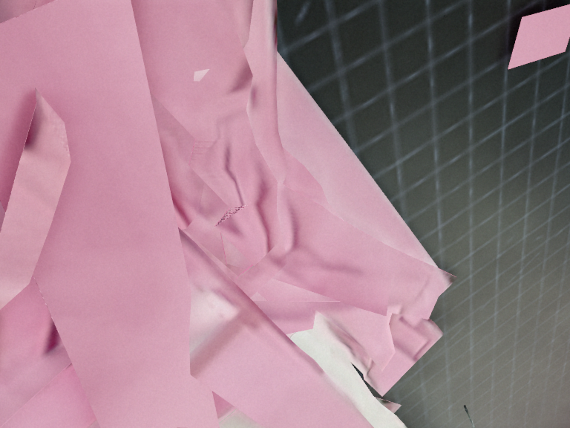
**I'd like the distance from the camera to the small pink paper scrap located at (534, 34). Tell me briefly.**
0.148 m.

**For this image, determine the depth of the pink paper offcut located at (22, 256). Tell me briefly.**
About 0.081 m from the camera.

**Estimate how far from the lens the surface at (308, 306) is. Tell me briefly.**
0.159 m.

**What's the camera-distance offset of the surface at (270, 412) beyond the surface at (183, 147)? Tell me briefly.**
The surface at (270, 412) sits 0.035 m further back.

